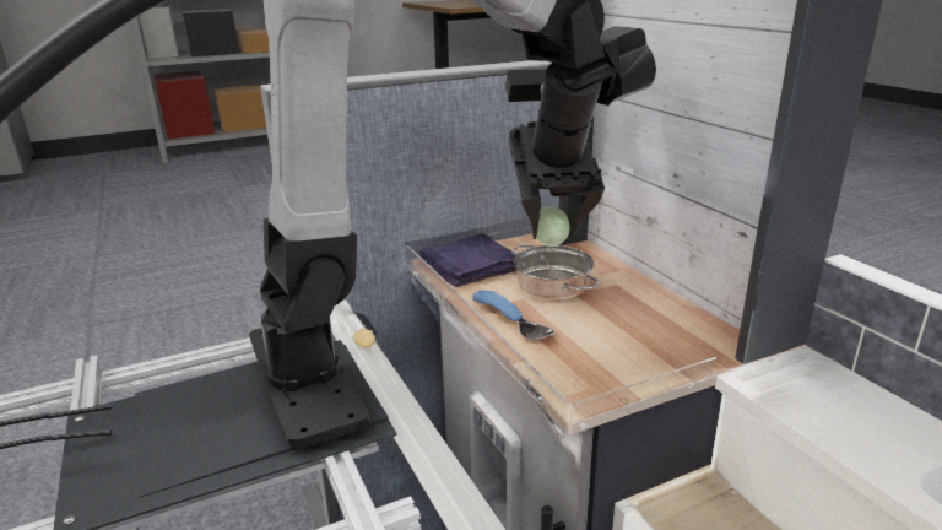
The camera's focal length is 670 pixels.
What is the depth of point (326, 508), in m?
1.058
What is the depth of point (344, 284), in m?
0.583
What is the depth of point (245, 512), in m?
1.297
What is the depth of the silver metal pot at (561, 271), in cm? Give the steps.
Real span ≈ 8.7 cm
Edges: (516, 272), (589, 272)
Span in the image = 589 - 516 = 73 px
Distance from the camera = focal length · real span / span in the image = 670 · 8.7 / 73 = 79.8 cm
